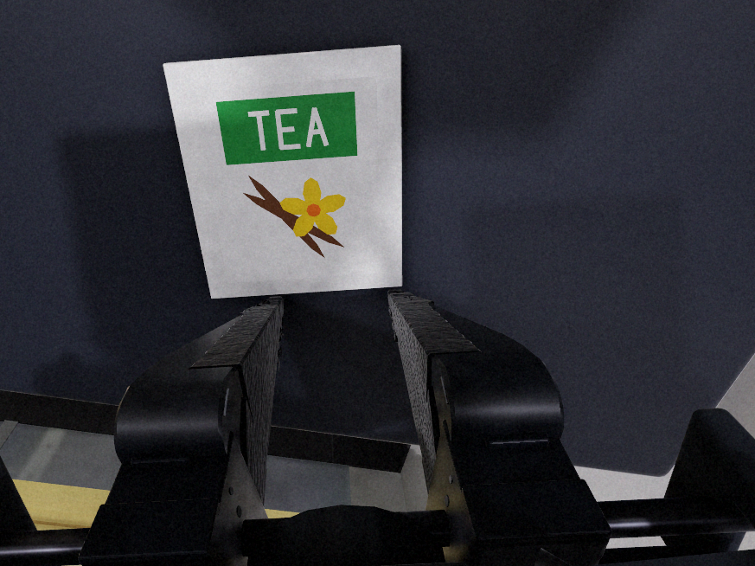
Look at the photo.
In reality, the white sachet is 6.4 centimetres wide.
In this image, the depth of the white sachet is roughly 15.8 centimetres.
